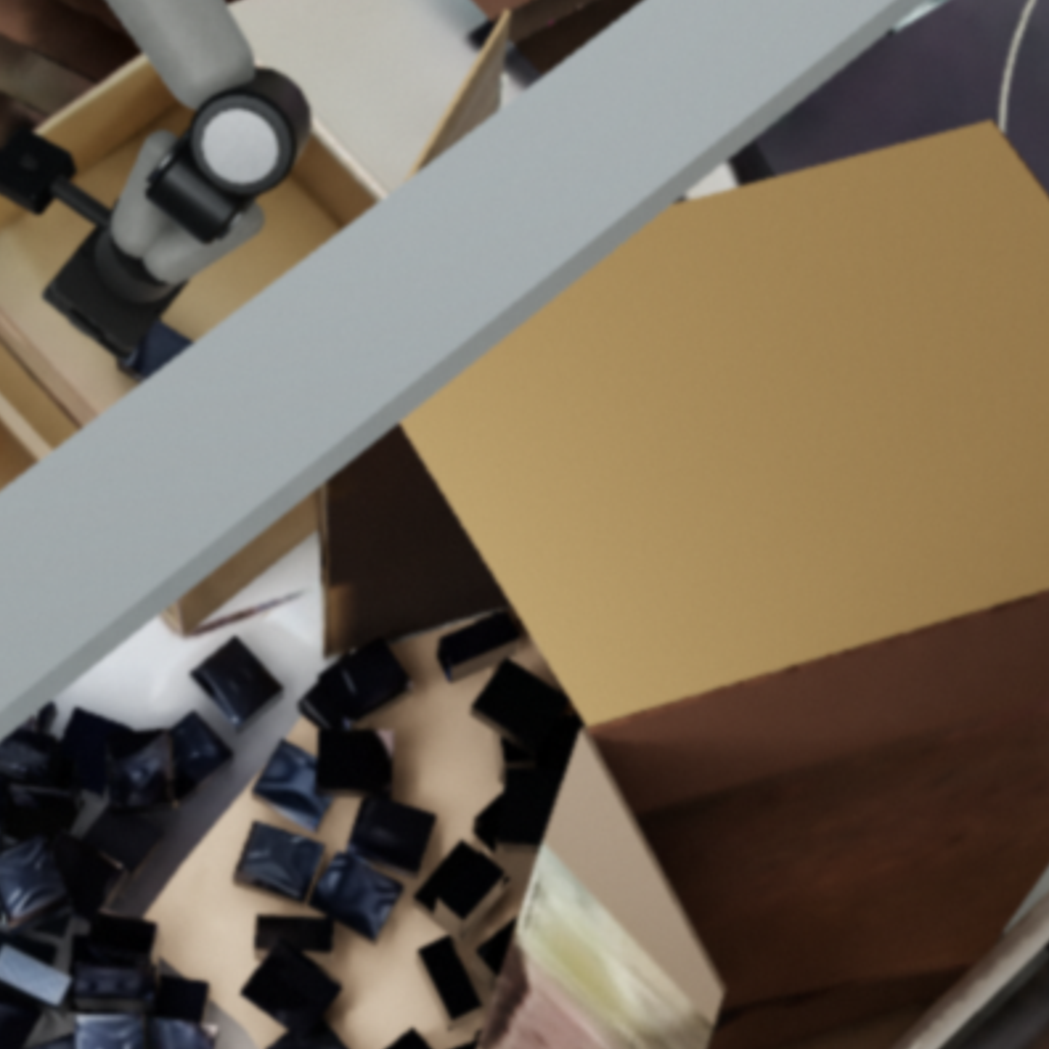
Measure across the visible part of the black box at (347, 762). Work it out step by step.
Physical span: about 5.1 cm
Opposite edges: (315, 761), (391, 765)
Span in the image = sqrt((391 - 315)^2 + (765 - 761)^2) = 76 px
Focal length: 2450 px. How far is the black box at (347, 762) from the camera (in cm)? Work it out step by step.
Depth = focal length * physical span / span in the image = 2450 * 5.1 / 76 = 164.4 cm
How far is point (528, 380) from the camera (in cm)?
118.5
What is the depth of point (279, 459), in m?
0.82
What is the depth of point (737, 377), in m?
1.19
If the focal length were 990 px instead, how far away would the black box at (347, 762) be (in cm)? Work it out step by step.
Depth = focal length * physical span / span in the image = 990 * 5.1 / 76 = 66.4 cm
